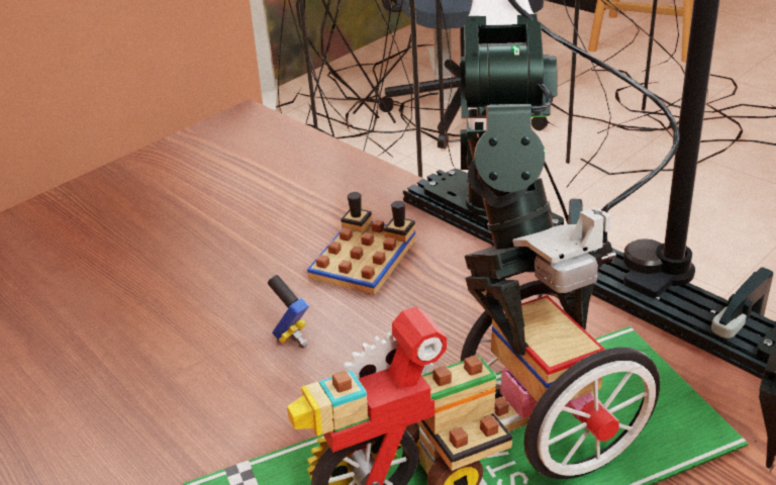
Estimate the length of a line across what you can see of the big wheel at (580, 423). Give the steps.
Real span ~ 14.7 cm
Endpoints: (535, 469), (648, 356)
Span in the image = sqrt((648 - 535)**2 + (469 - 356)**2) = 160 px
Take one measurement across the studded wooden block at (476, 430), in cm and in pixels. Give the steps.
Real span ~ 6.5 cm
Endpoints: (434, 446), (500, 421)
Span in the image = sqrt((500 - 434)**2 + (446 - 421)**2) = 71 px
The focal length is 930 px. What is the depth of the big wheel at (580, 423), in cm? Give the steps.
Distance = focal length * real span / span in the image = 930 * 14.7 / 160 = 85.4 cm
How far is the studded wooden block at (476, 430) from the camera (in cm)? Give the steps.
Distance = focal length * real span / span in the image = 930 * 6.5 / 71 = 85.1 cm
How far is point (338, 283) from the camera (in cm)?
117.1
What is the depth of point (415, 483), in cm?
90.6
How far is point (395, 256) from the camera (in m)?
1.194
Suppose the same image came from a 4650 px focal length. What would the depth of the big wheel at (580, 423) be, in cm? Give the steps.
Distance = focal length * real span / span in the image = 4650 * 14.7 / 160 = 427.2 cm
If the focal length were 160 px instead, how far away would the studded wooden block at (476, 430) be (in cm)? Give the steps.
Distance = focal length * real span / span in the image = 160 * 6.5 / 71 = 14.6 cm
